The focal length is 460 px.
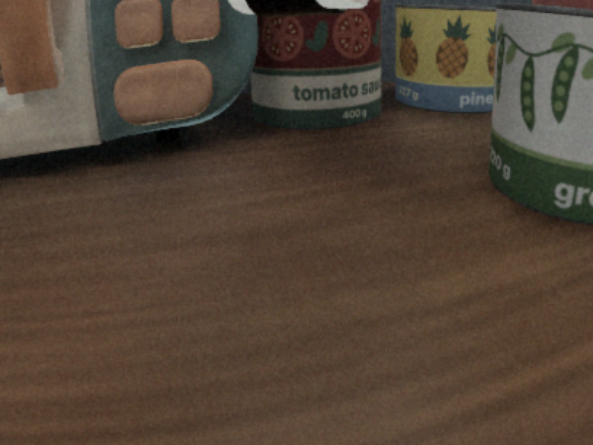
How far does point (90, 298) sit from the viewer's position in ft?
0.29

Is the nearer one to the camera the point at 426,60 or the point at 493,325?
the point at 493,325

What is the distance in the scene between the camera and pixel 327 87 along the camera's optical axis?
0.18m

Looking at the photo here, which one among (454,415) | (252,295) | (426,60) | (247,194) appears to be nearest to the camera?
(454,415)

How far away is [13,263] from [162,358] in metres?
0.06

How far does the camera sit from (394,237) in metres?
0.10

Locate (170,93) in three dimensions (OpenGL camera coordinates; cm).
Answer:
(-4.5, 4.3, -15.2)

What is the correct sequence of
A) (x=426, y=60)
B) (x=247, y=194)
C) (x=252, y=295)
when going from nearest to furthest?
(x=252, y=295), (x=247, y=194), (x=426, y=60)

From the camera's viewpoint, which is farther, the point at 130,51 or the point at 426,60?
the point at 426,60

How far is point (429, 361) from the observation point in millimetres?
69

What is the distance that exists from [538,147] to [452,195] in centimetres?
2.9

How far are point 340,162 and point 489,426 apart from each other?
11.0 centimetres

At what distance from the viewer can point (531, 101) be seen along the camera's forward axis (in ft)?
0.33

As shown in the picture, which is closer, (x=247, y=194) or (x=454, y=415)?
(x=454, y=415)

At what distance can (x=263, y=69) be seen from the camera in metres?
0.19

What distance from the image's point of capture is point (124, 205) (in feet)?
0.43

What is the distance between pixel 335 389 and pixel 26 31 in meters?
0.13

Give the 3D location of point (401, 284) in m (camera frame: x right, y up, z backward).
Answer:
(0.021, -0.013, -0.089)

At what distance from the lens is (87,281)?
9.5 cm

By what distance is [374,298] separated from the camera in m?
0.09

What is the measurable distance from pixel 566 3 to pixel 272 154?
10.9 centimetres

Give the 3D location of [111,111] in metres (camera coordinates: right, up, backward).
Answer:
(-0.067, 0.037, -0.152)
